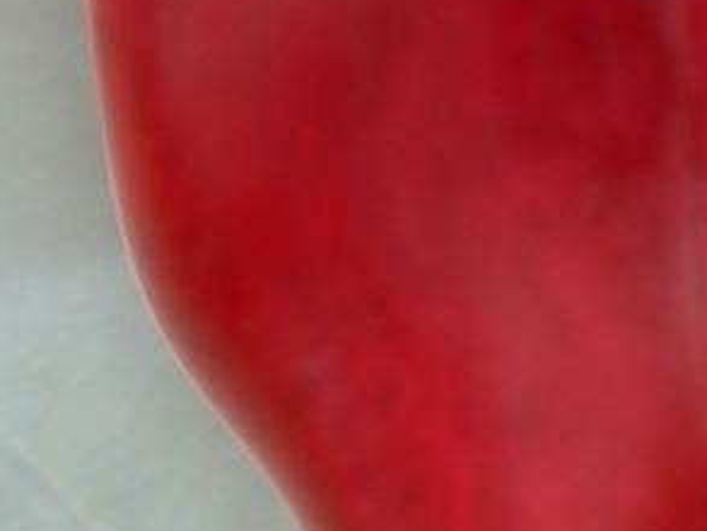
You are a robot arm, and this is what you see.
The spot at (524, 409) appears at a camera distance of 4 in.
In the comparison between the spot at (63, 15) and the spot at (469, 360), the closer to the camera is the spot at (469, 360).
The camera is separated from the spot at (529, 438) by 4 in.
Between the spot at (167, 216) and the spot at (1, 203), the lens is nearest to the spot at (167, 216).
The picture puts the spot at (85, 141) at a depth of 6 in.
